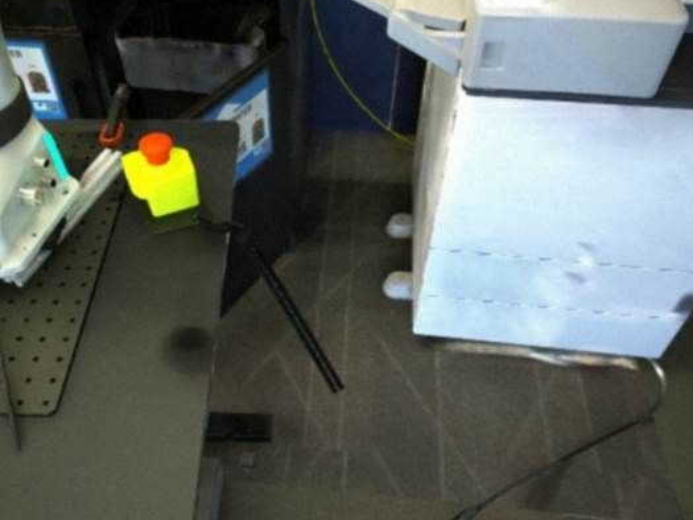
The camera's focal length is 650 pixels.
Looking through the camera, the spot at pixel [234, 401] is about 157 centimeters away.
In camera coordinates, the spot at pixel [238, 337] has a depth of 170 centimeters.
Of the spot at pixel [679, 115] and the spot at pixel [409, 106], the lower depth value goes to the spot at pixel [679, 115].
